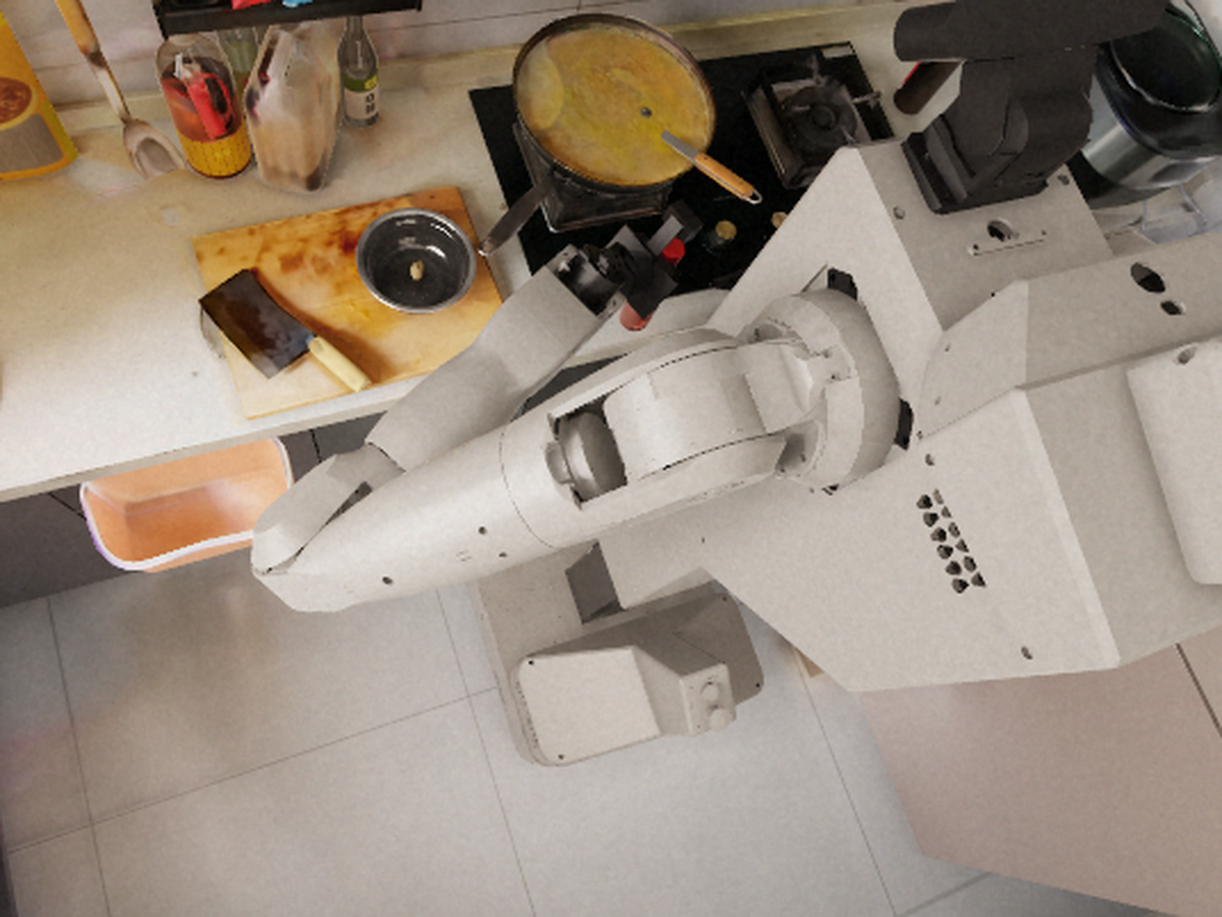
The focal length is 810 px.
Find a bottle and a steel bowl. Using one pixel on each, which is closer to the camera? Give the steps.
Bottle: at (215, 101), depth ≈ 111.6 cm
Steel bowl: at (381, 270), depth ≈ 124.8 cm
Comparison: 111.6 < 124.8
Answer: bottle
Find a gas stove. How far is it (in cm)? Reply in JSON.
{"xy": [794, 149], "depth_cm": 141.0}
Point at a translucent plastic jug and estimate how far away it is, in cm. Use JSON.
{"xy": [281, 117], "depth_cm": 112.4}
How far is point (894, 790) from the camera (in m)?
1.991
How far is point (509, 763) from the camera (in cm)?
184.0
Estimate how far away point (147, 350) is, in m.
1.164
